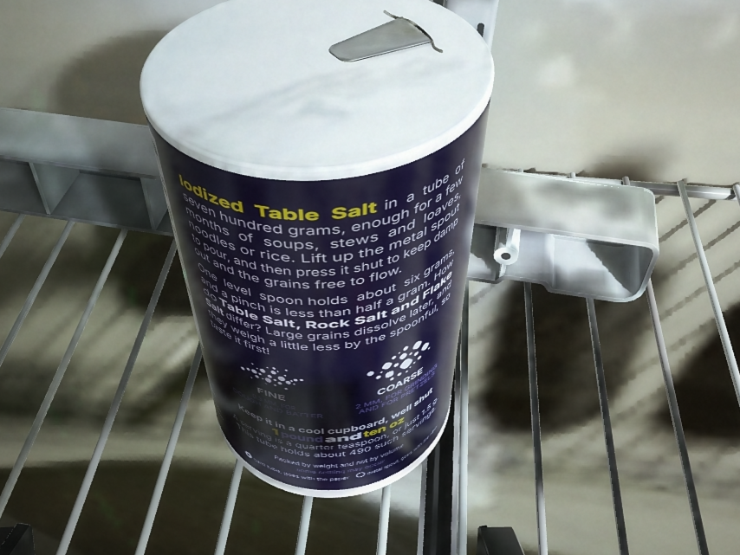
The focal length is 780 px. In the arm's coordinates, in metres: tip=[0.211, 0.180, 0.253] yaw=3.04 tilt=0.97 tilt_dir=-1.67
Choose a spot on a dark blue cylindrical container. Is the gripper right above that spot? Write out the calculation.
Dark blue cylindrical container: at (344, 379)
Where the gripper would land: below the image
Error right in the image ~ 0.017 m
Error up in the image ~ 0.059 m
Image right, in the arm's axes = (cos(yaw), sin(yaw)) = (cos(3.04), sin(3.04)) = (-0.995, 0.101)
Image up, in the arm's axes = (-sin(yaw), cos(yaw)) = (-0.101, -0.995)
Move = error right * image right + error up * image up = 0.017 * (-0.995, 0.101) + 0.059 * (-0.101, -0.995) = (-0.023, -0.057) m
Target = tip + move = (0.211, 0.180) + (-0.023, -0.057) = (0.188, 0.123) m
Length of the move = sqrt((-0.023)**2 + (-0.057)**2) = 0.061 m
Lined up (within 0.02 m)? 0.061 >= 0.02, so no
